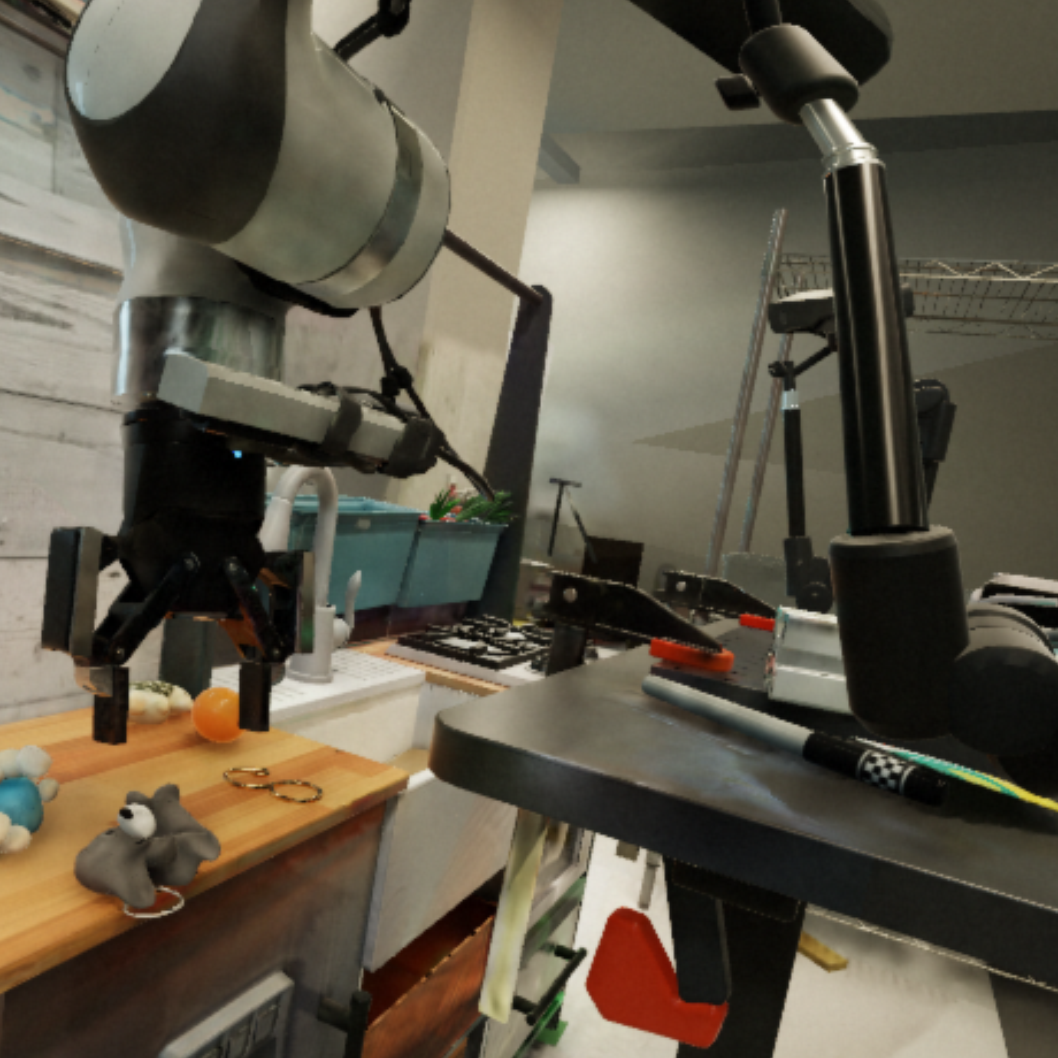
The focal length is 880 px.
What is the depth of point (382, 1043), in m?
0.761
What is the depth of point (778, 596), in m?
1.704
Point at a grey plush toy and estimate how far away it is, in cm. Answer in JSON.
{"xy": [152, 831], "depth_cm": 42.7}
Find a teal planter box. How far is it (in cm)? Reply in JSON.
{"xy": [433, 580], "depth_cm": 117.6}
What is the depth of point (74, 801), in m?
0.521
